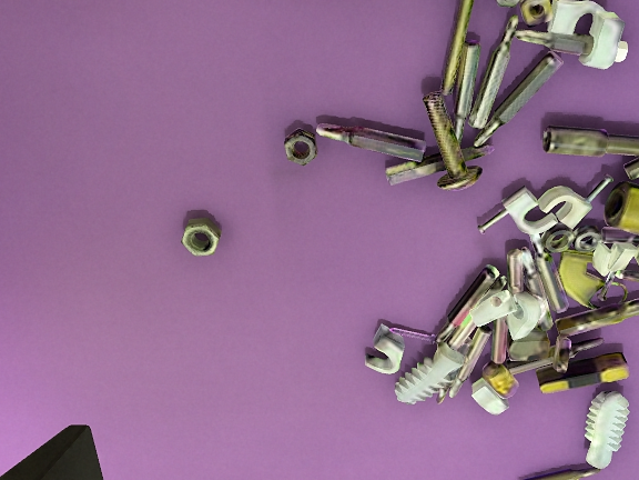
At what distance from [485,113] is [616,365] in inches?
3.74

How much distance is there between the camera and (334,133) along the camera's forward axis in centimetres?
19.0

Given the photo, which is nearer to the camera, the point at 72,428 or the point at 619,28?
the point at 72,428

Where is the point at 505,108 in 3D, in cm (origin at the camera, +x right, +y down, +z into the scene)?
(4.8, -3.4, 18.4)

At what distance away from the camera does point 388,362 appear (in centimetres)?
23.1

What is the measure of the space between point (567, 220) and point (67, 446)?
145mm

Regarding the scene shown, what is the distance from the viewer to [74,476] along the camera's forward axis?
0.106 metres

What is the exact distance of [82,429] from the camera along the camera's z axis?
109 millimetres

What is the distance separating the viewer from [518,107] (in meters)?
0.183

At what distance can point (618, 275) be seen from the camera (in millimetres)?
209

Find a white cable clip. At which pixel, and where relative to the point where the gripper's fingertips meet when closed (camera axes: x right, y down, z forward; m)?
(571, 209), offset (0.059, -0.042, 0.083)

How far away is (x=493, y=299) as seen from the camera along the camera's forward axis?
0.198 metres

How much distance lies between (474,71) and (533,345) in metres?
0.088

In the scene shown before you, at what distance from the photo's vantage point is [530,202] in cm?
19.6

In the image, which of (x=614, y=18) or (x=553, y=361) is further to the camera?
(x=553, y=361)

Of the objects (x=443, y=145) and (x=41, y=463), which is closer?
(x=41, y=463)

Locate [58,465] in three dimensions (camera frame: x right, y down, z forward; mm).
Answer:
(-35, 30, 100)

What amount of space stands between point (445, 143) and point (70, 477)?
0.395ft
